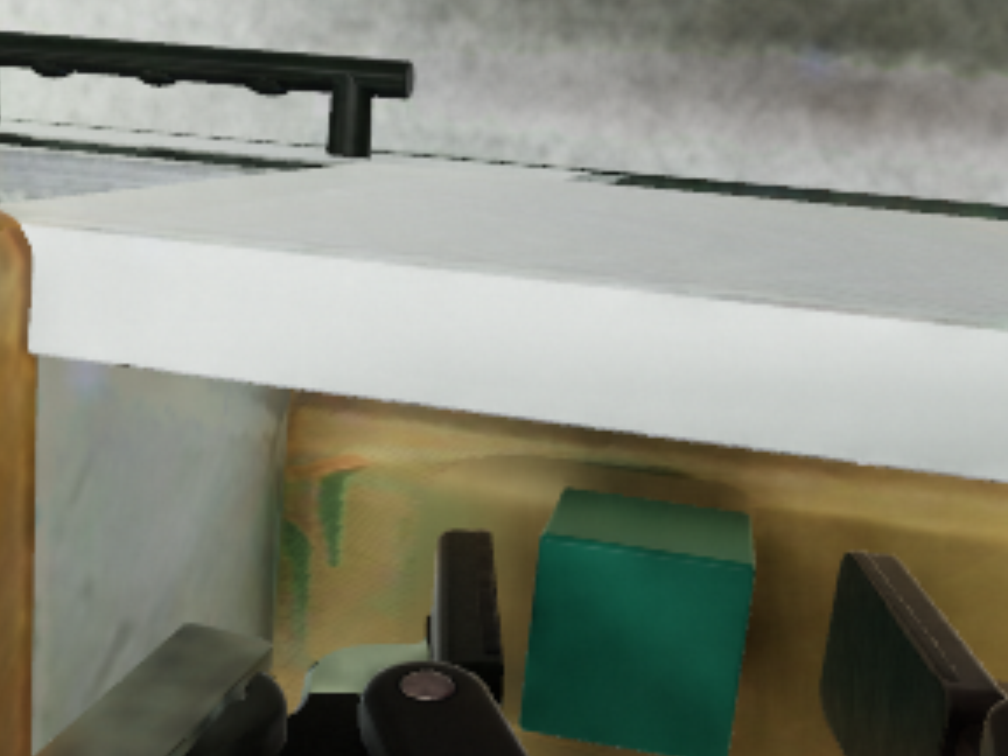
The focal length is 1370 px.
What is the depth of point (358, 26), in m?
0.68
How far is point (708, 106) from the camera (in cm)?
64.3
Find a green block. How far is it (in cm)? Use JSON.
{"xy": [649, 638], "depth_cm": 17.2}
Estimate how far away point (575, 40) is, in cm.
65.3
